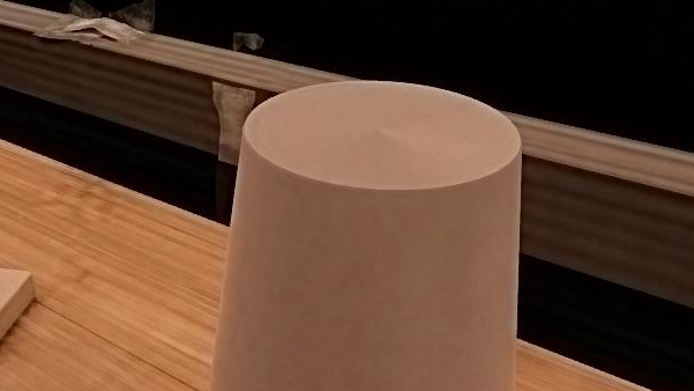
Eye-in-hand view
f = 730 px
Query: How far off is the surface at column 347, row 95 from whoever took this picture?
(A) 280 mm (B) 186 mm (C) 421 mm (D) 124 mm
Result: B
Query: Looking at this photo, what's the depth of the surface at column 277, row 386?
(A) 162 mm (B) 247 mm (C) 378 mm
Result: A
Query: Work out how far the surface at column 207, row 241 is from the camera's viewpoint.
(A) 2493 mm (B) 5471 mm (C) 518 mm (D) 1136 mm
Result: C
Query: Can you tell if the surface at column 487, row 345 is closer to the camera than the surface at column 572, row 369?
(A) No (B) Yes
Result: B
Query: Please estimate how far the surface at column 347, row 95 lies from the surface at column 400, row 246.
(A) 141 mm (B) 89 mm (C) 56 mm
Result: C
